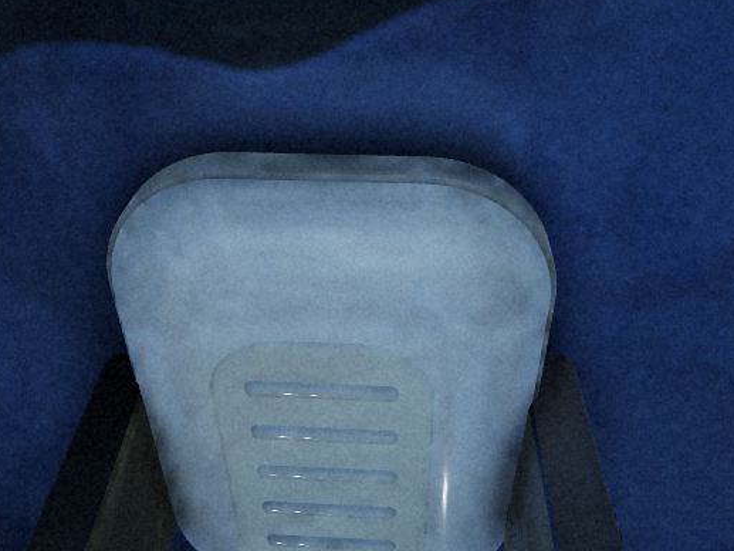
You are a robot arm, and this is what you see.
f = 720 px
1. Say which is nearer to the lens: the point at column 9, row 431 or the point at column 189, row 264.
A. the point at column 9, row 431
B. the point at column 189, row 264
B.
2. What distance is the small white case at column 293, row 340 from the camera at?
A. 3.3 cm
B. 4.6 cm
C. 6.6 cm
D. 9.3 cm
C.
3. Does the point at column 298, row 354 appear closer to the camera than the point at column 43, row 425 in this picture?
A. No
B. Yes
B.
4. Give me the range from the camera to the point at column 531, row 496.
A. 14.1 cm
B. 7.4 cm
B.
